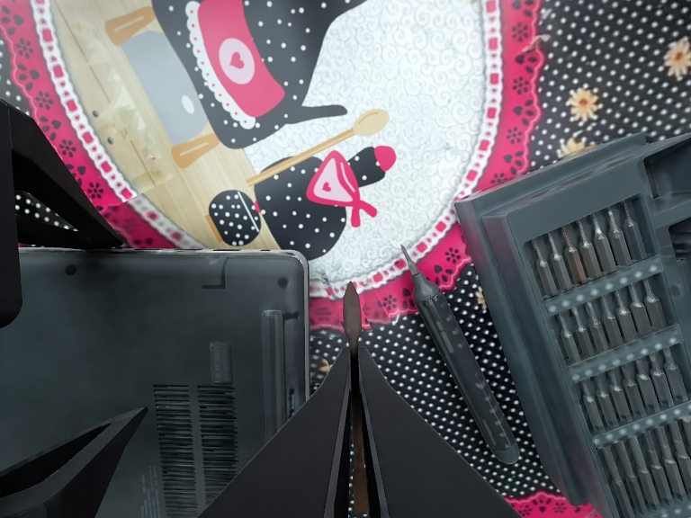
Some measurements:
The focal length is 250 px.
From the lens, the grey laptop at pixel 144,252 is about 0.14m away.
Relative to the camera, the dark grey bit case at pixel 545,427 sits at a depth of 0.14m.
Looking at the point at 524,405 and the point at 674,306, the camera sits closer to the point at 674,306.
